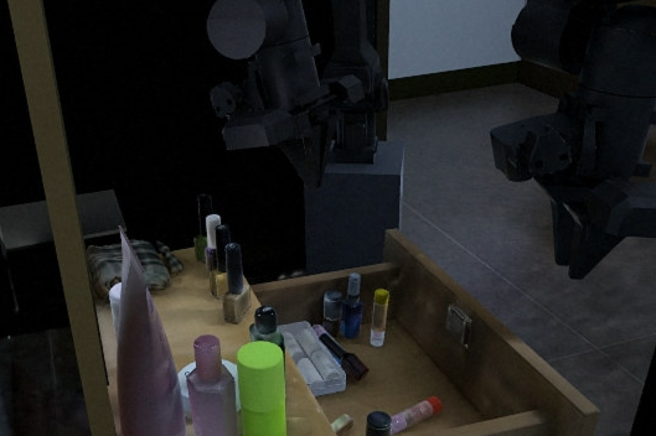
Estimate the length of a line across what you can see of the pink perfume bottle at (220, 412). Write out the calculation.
True size ≈ 3.4 cm
Edges: (192, 416), (236, 410)
Size in pixels = sqrt((236 - 192)^2 + (416 - 410)^2) = 44 px
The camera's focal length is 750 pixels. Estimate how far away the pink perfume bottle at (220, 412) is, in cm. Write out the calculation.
Distance from the camera = focal length * true size / size in pixels = 750 * 3.4 / 44 = 58.0 cm
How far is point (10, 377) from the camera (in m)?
1.75
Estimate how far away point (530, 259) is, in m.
2.09
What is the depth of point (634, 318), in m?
1.79
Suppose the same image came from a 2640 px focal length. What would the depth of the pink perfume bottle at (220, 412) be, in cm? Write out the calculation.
Distance from the camera = focal length * true size / size in pixels = 2640 * 3.4 / 44 = 204.0 cm
